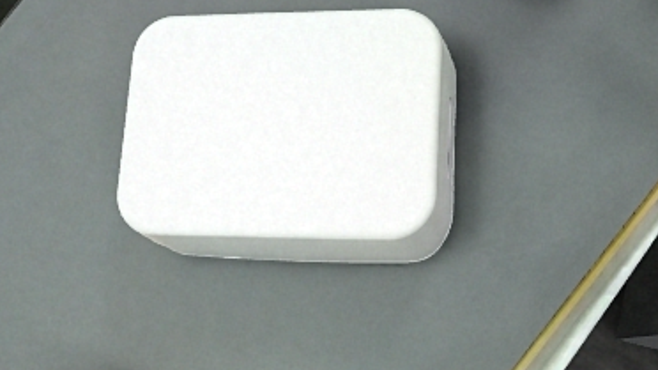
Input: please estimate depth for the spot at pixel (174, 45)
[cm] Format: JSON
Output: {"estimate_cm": 72.0}
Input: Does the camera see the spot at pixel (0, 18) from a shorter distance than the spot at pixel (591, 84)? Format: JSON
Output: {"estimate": false}
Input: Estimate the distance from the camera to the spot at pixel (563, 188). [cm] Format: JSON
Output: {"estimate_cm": 71.6}
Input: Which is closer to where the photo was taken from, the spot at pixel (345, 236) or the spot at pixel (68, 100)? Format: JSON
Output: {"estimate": "spot at pixel (345, 236)"}
